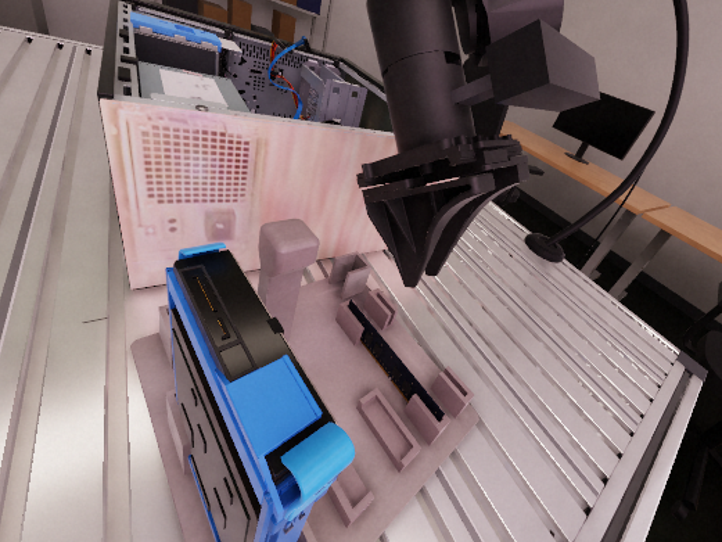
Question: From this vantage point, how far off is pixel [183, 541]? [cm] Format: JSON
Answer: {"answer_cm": 22.9}

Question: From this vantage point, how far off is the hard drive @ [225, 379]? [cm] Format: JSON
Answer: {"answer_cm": 12.7}

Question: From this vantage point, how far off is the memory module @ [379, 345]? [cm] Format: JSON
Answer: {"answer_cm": 30.7}

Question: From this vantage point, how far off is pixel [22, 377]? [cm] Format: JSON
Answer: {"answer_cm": 28.2}

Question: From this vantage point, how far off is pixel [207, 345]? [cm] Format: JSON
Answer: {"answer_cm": 14.2}

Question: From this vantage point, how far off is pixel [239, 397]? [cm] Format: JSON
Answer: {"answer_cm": 12.1}

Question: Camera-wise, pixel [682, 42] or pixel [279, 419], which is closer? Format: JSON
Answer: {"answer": "pixel [279, 419]"}

